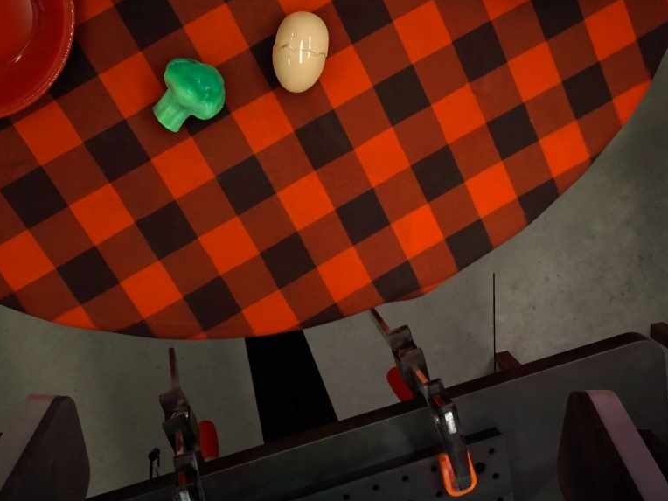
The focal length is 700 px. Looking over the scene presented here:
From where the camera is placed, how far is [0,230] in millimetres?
597

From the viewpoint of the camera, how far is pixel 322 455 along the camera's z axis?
56.9cm

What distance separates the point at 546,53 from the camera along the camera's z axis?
64.5 centimetres

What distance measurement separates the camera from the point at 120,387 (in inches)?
56.46

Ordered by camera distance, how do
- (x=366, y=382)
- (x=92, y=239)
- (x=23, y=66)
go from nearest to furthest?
1. (x=23, y=66)
2. (x=92, y=239)
3. (x=366, y=382)

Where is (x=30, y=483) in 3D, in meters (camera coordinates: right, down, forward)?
(-0.045, 0.034, 0.103)

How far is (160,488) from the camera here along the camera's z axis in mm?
550

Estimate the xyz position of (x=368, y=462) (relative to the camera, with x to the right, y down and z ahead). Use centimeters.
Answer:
(2.9, 17.7, 58.0)

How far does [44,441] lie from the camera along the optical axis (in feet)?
0.354

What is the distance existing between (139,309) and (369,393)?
979 mm

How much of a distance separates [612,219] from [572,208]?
10.3 cm

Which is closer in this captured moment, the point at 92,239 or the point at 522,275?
the point at 92,239

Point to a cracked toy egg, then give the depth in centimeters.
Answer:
[287, 60], 56.4 centimeters

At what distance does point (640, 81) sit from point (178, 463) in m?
0.542

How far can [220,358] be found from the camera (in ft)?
4.784

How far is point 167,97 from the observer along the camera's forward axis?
56.4 cm

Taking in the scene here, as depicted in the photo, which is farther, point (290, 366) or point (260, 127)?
point (290, 366)

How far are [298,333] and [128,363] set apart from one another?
632mm
